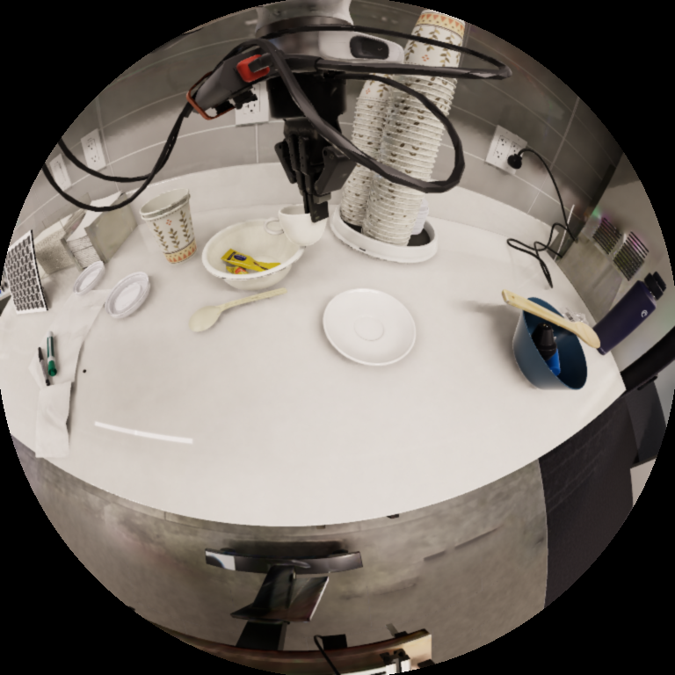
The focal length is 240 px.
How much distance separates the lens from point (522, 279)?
446 millimetres

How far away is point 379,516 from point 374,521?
896 mm

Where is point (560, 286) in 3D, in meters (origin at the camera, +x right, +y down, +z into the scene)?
(0.692, -0.157, 0.485)

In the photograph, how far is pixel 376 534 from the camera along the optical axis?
0.766m

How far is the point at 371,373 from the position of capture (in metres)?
0.269

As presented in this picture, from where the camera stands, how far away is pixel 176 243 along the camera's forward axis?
11.89 inches

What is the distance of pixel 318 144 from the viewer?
16.1cm

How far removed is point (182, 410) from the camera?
8.49 inches

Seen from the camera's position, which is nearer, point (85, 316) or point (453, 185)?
point (453, 185)

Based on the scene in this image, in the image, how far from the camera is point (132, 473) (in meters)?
0.161

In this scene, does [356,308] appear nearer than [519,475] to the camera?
Yes

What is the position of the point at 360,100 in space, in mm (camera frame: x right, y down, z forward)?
(38, -386, 242)

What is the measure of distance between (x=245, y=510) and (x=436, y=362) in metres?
0.280

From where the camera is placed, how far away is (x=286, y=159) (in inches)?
8.45

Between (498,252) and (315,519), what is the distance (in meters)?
0.684

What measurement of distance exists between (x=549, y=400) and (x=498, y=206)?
54.6 centimetres

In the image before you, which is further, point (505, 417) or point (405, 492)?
point (505, 417)
